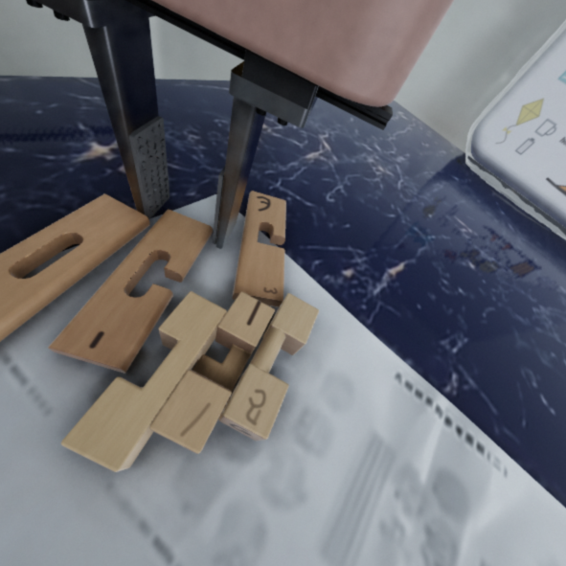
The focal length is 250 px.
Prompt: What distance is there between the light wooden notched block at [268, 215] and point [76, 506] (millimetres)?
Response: 164

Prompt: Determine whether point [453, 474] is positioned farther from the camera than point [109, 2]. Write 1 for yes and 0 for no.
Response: 1

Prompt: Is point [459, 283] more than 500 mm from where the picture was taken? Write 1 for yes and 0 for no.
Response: 0

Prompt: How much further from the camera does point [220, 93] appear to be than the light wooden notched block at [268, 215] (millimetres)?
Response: 102

